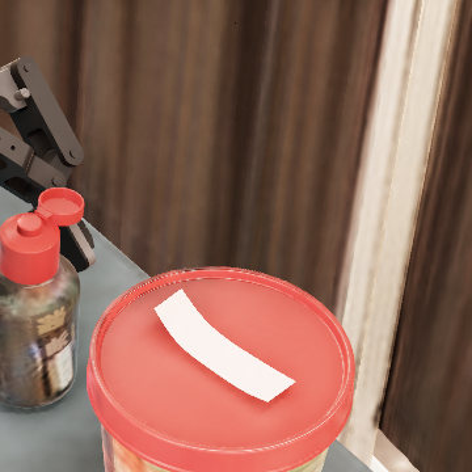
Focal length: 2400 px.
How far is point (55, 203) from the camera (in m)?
1.150
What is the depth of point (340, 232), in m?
1.836
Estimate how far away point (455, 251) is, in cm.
176.3
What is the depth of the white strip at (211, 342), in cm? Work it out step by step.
Actual size ≈ 6.7 cm
Opposite edges: (162, 302), (276, 395)
Size in the image = √((276 − 162)² + (395 − 302)²) = 147 px
Distance = focal length × actual size / size in the image = 2400 × 6.7 / 147 = 109.4 cm
